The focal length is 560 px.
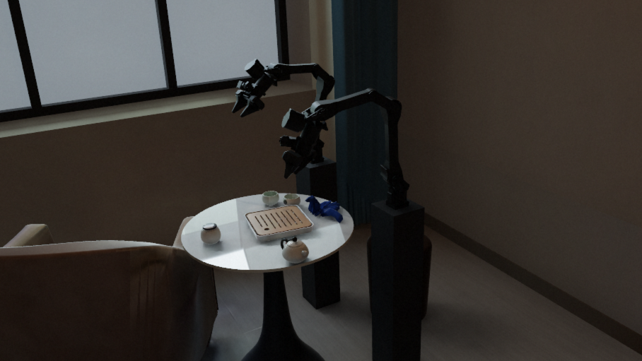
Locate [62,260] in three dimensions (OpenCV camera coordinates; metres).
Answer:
(-0.719, 0.222, 1.551)

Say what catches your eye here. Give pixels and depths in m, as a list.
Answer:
- armchair (44,326): 1.672 m
- white rectangular tray (275,235): 1.865 m
- blue cloth (330,207): 2.061 m

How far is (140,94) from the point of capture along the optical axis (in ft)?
10.65

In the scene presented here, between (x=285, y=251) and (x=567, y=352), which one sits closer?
(x=285, y=251)

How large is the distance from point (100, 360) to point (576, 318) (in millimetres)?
2079

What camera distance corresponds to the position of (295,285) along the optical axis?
3.00 m

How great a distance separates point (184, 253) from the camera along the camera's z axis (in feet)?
6.72

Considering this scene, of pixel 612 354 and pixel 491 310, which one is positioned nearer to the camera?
pixel 612 354

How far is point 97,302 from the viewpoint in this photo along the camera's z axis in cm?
165.5

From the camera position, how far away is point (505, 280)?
2.99 meters

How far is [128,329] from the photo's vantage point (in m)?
1.76

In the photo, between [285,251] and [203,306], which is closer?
[285,251]

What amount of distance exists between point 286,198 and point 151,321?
63.6 centimetres

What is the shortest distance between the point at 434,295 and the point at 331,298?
1.723 feet

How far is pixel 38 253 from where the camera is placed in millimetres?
1546

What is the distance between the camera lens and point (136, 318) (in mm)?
1763

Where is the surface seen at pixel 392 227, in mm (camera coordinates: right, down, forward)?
(254, 168, 2040)

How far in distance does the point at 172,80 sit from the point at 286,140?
5.470 feet
